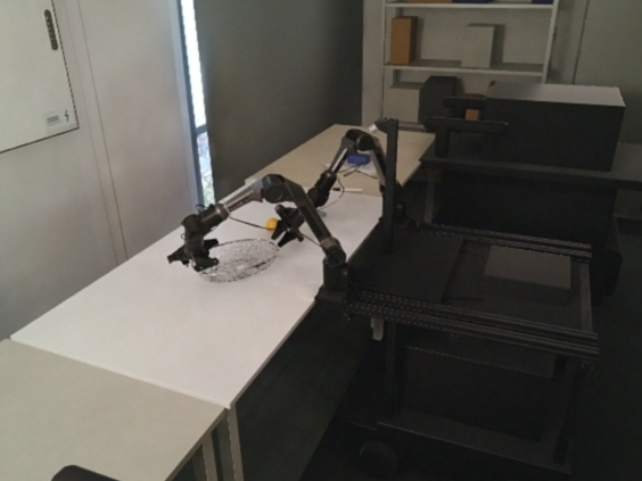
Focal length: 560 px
From where this photo was taken, how far away is the surface at x=239, y=229? (in m) Answer in a sentence. Answer: The camera sees the surface at x=239, y=229 at a depth of 2.27 m.
Would you say the surface at x=476, y=409 is behind the surface at x=123, y=97, depth-wise, from the camera's view? Answer: no
Of the two, the surface at x=161, y=268 and the surface at x=110, y=47, which one is farther back? Answer in a sentence. Answer: Seen from the camera, of the surface at x=161, y=268 and the surface at x=110, y=47 the further one is the surface at x=110, y=47.
The surface at x=302, y=249: less than 0.93 m from camera? Answer: no
Can you tell how far the surface at x=250, y=300 is from the camera? (in m) Answer in a sentence. Answer: The depth of the surface at x=250, y=300 is 1.77 m.
